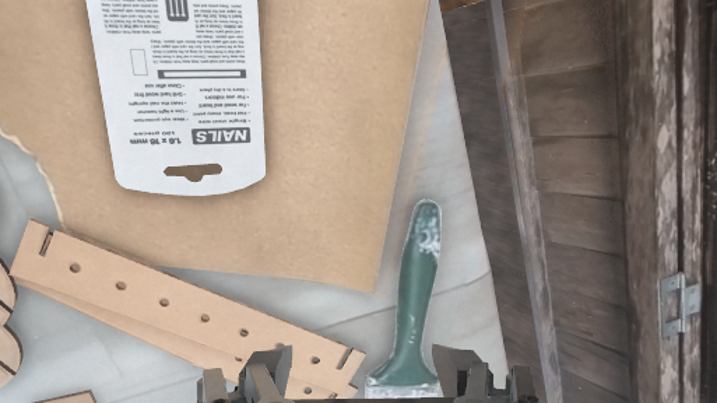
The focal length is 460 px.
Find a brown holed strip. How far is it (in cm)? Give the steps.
Location: (185, 305)
Edges: (19, 246), (356, 370)
Size in pixels = √((356 − 19)² + (370 − 246)²) = 359 px
Real size ≈ 19.6 cm
Distance = focal length × real size / size in pixels = 460 × 19.6 / 359 = 25.1 cm
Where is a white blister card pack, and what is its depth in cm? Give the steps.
Location: (199, 87)
Edges: (102, 99), (262, 92)
Size in pixels = √((262 − 102)² + (99 − 92)²) = 160 px
Real size ≈ 7.4 cm
Distance = focal length × real size / size in pixels = 460 × 7.4 / 160 = 21.3 cm
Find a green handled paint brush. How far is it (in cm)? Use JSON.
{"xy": [399, 382], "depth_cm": 29.8}
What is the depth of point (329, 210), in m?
0.258
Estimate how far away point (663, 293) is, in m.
0.520
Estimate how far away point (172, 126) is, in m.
0.225
